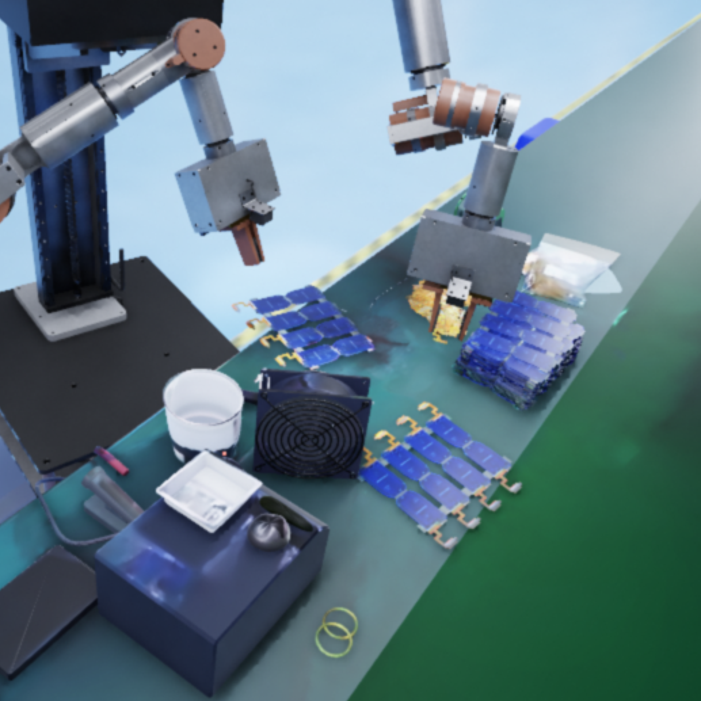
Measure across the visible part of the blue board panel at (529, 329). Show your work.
Actual size ≈ 10.8 cm
Edges: (488, 313), (562, 342)
Size in pixels = √((562 - 488)² + (342 - 313)²) = 79 px
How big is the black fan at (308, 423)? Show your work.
Actual size ≈ 12.2 cm
Edges: (256, 422), (367, 426)
Size in pixels = √((367 - 256)² + (426 - 422)²) = 111 px
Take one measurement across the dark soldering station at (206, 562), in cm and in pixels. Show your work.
Actual size ≈ 17.8 cm
Edges: (138, 643), (270, 489)
Size in pixels = √((270 - 138)² + (643 - 489)²) = 203 px
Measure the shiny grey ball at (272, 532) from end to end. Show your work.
Actual size ≈ 3.8 cm
Edges: (246, 532), (289, 532)
Size in pixels = 289 - 246 = 43 px
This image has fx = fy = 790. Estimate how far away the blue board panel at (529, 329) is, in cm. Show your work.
Depth = focal length × actual size / size in pixels = 790 × 10.8 / 79 = 108.0 cm
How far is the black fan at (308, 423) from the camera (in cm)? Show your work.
Depth = focal length × actual size / size in pixels = 790 × 12.2 / 111 = 86.8 cm
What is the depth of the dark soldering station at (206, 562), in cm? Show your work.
Depth = focal length × actual size / size in pixels = 790 × 17.8 / 203 = 69.3 cm
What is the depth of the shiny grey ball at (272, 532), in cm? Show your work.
Depth = focal length × actual size / size in pixels = 790 × 3.8 / 43 = 69.8 cm
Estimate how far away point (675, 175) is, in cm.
172.6
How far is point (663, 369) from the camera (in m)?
1.15
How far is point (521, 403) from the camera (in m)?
1.02
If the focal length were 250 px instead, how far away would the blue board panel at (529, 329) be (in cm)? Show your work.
Depth = focal length × actual size / size in pixels = 250 × 10.8 / 79 = 34.2 cm
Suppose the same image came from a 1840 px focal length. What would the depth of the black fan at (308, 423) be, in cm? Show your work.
Depth = focal length × actual size / size in pixels = 1840 × 12.2 / 111 = 202.2 cm
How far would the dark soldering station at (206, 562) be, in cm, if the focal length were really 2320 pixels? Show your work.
Depth = focal length × actual size / size in pixels = 2320 × 17.8 / 203 = 203.4 cm
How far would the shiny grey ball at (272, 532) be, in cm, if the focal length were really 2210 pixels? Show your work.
Depth = focal length × actual size / size in pixels = 2210 × 3.8 / 43 = 195.3 cm
